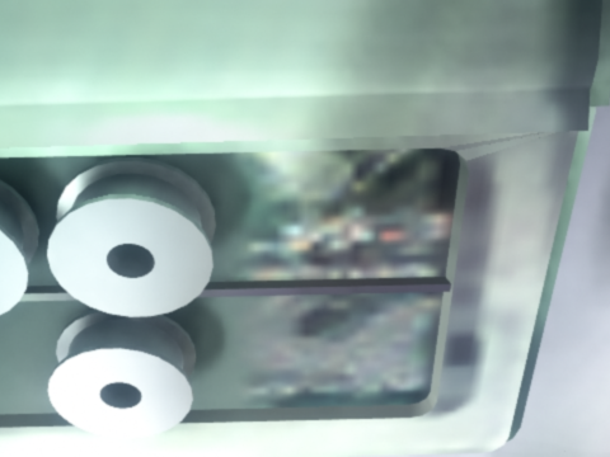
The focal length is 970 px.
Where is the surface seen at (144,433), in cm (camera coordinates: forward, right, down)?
(14.5, -2.4, 3.1)

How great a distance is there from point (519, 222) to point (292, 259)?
31mm

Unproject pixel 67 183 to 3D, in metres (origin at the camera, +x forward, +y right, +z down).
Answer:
(0.122, -0.030, -0.006)

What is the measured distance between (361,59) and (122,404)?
0.063 meters

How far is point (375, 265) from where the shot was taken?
0.135 metres

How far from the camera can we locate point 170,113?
115 millimetres

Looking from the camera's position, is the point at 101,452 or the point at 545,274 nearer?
the point at 545,274

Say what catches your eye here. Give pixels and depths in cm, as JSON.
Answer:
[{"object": "bobbin", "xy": [90, 387], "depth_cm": 13.7}]

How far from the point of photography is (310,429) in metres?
0.156

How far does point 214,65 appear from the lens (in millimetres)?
112

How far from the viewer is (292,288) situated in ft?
0.444

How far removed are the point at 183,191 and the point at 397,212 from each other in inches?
1.11

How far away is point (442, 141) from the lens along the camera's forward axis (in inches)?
4.65

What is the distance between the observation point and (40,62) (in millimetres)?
111

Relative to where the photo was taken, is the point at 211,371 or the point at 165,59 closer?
the point at 165,59

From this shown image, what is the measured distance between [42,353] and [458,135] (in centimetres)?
7.1

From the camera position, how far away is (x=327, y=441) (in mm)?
159

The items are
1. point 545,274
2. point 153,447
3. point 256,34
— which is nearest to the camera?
point 256,34
